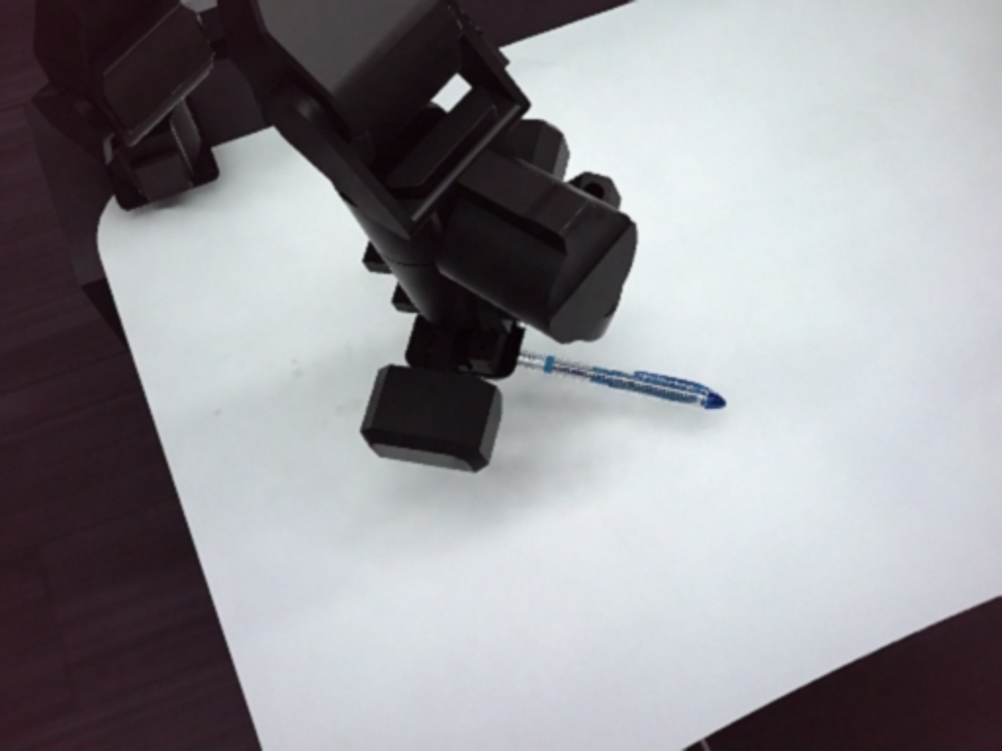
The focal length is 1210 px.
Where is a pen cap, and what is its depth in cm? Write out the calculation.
Pixel: (668, 388)
Edge pixels: (612, 378), (725, 400)
Size in pixels = √((725 - 612)² + (400 - 378)²) = 115 px
Real size ≈ 6.3 cm
Depth = focal length · real size / size in pixels = 1210 · 6.3 / 115 = 66.3 cm
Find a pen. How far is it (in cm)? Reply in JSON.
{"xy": [592, 374], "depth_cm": 66.9}
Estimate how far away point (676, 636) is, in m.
0.650
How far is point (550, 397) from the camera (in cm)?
70.0
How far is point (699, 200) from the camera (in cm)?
74.8
